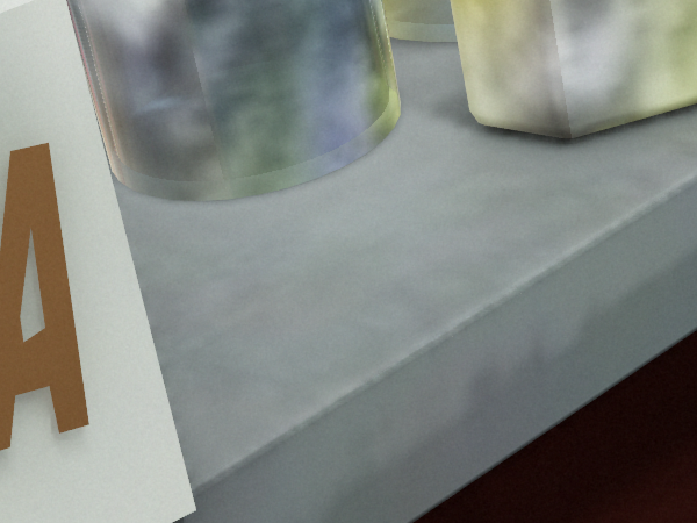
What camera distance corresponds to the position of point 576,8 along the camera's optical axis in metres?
0.476

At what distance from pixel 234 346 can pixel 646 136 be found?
111 millimetres

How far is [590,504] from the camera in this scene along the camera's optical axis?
62.2 centimetres

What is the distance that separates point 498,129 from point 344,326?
0.289 feet

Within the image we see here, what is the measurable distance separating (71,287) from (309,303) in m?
0.096

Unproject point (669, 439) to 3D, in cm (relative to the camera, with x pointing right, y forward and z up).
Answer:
(9.3, 64.4, -5.1)

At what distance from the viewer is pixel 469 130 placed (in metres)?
0.508

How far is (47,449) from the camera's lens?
0.367 m

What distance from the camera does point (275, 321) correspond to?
1.457 ft

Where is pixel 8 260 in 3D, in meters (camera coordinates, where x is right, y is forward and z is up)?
(-0.054, 0.349, 0.000)

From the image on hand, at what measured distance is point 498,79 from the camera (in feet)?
1.617

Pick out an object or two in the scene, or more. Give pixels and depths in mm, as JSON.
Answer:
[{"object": "mottled cylindrical container", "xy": [239, 58], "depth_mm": 482}]

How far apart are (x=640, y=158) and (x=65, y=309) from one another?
0.166 m

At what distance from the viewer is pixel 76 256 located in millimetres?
359

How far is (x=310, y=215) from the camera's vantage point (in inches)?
19.05
